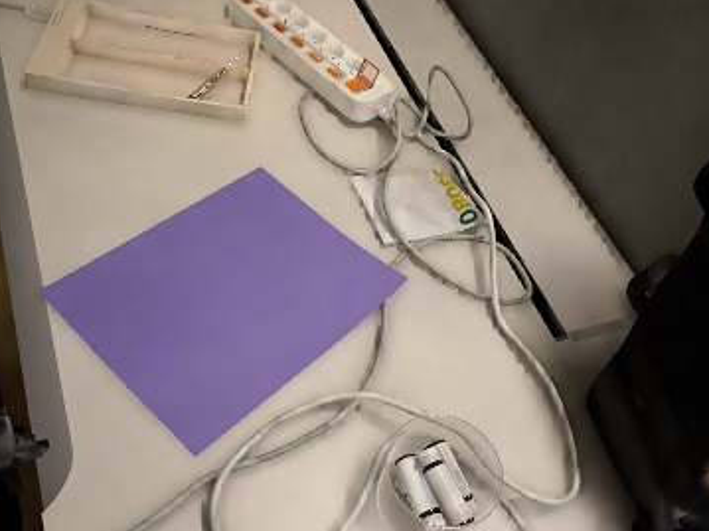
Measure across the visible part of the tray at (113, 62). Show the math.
Real size ≈ 28.5 cm
Opposite edges: (39, 41), (254, 77)
Size in pixels = sqrt((254 - 39)^2 + (77 - 41)^2) = 218 px
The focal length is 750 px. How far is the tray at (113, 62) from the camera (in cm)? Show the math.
Distance from the camera = focal length * real size / size in pixels = 750 * 28.5 / 218 = 98.1 cm
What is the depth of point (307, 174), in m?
0.996
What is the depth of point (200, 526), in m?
0.698
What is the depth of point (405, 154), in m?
1.057
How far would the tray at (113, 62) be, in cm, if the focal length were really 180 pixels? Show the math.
Distance from the camera = focal length * real size / size in pixels = 180 * 28.5 / 218 = 23.5 cm
